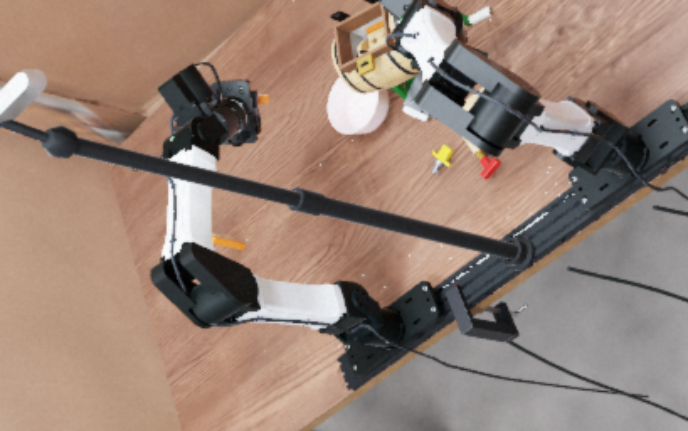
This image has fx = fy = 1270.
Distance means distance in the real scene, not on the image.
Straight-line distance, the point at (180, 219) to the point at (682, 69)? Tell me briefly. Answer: About 2.5ft, straight-line.
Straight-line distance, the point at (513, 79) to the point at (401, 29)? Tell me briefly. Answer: About 0.9ft, straight-line.
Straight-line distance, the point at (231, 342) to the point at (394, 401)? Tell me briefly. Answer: About 2.6ft, straight-line.
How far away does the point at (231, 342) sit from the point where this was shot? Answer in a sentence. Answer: The camera is 7.9ft from the point at (231, 342).
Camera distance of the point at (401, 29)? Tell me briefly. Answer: 5.7ft from the camera.
